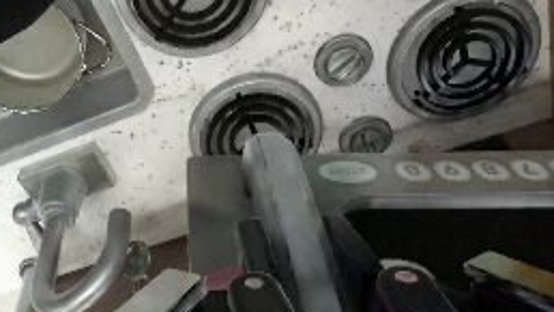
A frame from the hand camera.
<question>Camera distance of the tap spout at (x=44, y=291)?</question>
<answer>From where the picture was taken, the tap spout at (x=44, y=291) is about 38.4cm away.</answer>
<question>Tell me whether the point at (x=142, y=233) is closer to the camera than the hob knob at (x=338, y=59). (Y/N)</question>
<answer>N.</answer>
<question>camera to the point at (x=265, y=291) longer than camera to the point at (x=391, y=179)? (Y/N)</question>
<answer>N.</answer>
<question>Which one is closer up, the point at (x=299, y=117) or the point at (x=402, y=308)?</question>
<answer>Looking at the point at (x=299, y=117) and the point at (x=402, y=308), the camera sits closer to the point at (x=402, y=308).</answer>
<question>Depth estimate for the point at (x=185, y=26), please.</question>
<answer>The image puts the point at (x=185, y=26) at a depth of 43.6cm.</answer>
